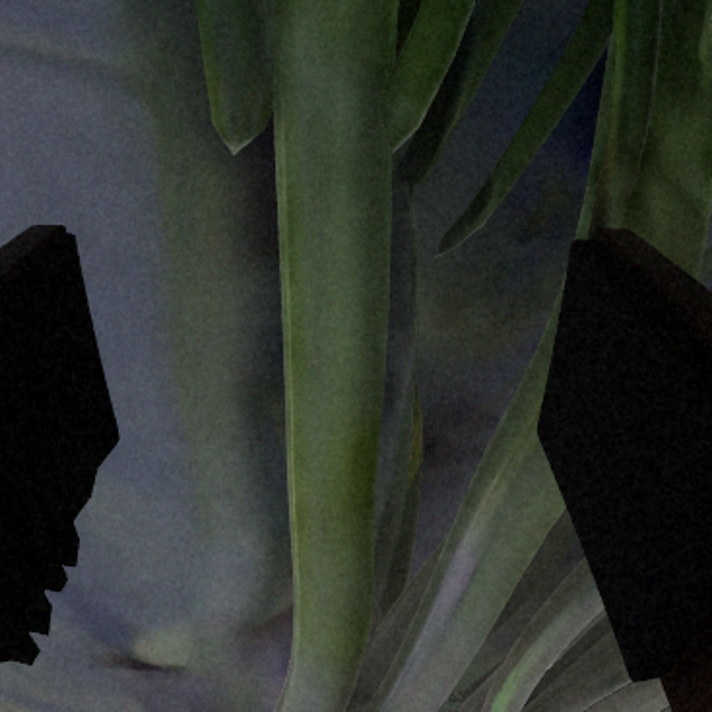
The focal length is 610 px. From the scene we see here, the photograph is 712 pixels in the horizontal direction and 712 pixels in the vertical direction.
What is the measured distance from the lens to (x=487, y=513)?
0.152 m

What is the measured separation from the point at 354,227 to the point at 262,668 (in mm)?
234

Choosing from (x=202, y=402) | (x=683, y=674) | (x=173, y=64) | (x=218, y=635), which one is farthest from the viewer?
(x=218, y=635)

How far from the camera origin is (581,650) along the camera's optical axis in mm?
280

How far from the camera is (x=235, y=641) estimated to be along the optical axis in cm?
25.5

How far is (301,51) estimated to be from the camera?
10.8 centimetres

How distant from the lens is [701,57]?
0.104 metres

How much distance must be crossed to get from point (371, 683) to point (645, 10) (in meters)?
0.257

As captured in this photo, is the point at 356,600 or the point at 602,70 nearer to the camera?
the point at 602,70

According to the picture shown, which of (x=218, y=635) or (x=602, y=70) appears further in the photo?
(x=218, y=635)

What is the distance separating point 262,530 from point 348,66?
0.158m

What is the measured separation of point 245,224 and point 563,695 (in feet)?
0.848

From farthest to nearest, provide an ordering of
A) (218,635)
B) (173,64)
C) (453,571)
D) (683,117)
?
(218,635), (453,571), (173,64), (683,117)

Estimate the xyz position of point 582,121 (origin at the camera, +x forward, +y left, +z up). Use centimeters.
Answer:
(15.5, -6.4, 6.4)

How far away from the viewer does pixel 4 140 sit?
0.480 feet

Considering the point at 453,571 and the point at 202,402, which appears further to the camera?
the point at 202,402

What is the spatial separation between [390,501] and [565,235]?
101 mm

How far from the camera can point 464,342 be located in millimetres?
194

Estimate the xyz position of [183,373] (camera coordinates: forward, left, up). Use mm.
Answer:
(179, 51, -6)

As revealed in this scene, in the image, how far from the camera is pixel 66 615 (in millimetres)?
238

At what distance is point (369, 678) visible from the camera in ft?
0.781

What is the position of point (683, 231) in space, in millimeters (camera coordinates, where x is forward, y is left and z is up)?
(117, -70, 25)

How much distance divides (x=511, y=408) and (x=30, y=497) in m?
0.119
